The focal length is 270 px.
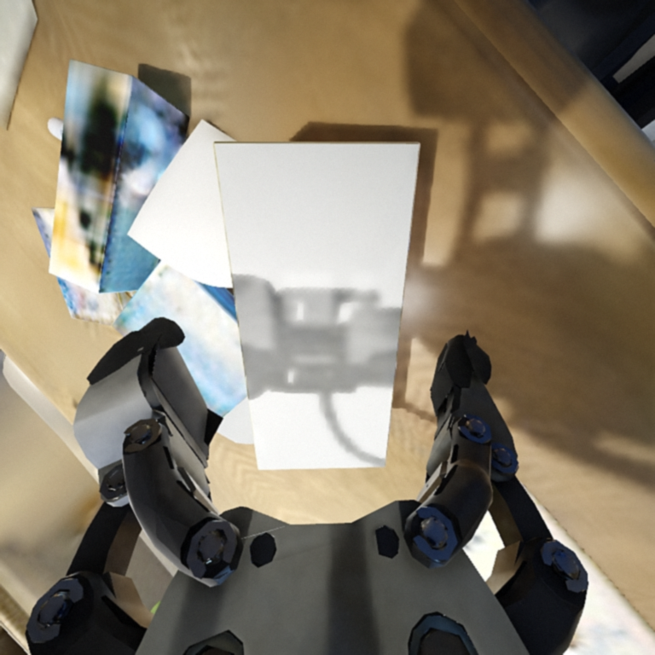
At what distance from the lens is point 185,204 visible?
168mm

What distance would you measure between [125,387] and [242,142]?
89mm

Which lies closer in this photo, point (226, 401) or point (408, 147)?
point (408, 147)

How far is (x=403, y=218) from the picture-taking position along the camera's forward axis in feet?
0.36

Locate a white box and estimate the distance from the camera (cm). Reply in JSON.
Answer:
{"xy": [333, 267], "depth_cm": 11.5}

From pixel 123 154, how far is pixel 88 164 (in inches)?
0.94

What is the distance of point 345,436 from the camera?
151 millimetres

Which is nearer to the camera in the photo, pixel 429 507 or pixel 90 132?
pixel 429 507

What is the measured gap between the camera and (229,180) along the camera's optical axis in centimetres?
10.2

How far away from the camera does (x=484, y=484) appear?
6.0cm

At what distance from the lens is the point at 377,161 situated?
101mm

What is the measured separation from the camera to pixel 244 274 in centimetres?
11.6

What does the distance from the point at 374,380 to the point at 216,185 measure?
149mm

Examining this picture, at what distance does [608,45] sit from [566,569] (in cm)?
60.8

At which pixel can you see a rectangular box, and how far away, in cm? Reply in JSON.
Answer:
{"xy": [95, 174], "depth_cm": 15.5}

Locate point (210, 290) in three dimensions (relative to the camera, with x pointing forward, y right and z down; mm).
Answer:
(183, -79, -25)

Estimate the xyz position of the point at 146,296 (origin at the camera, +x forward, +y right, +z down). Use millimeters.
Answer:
(184, -122, -21)

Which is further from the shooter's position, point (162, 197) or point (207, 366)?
point (207, 366)

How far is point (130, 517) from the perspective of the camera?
0.237 feet
